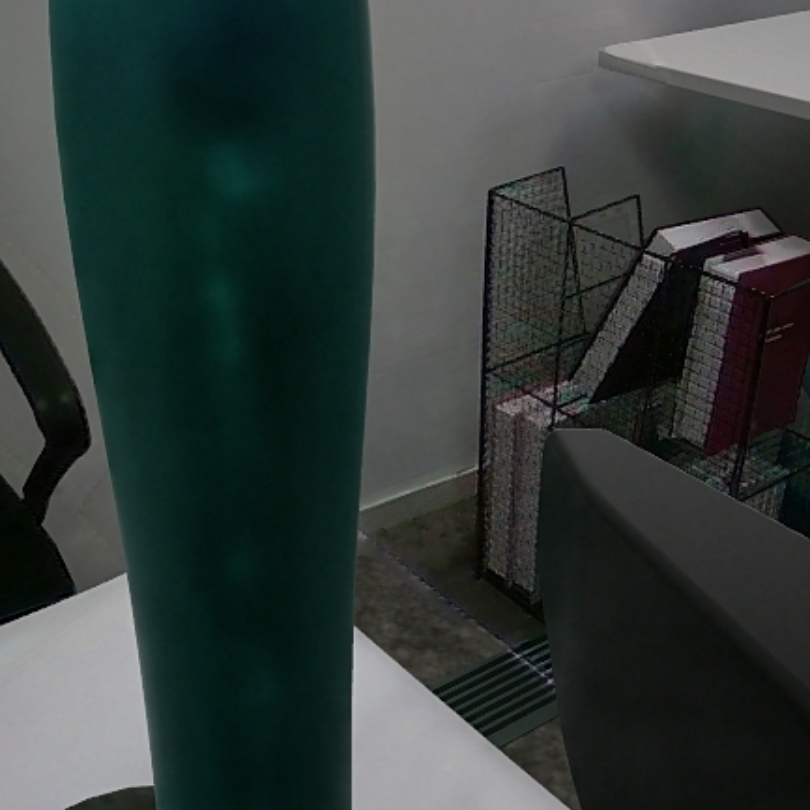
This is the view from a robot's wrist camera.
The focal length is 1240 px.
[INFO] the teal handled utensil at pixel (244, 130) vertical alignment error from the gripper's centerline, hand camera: 2.5 cm up.
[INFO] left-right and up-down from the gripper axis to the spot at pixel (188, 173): 0.3 cm to the left, then 2.2 cm up.
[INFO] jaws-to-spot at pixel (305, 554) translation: 0.5 cm to the right, then 1.1 cm down, then 1.1 cm forward.
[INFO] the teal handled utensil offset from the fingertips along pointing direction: 0.6 cm.
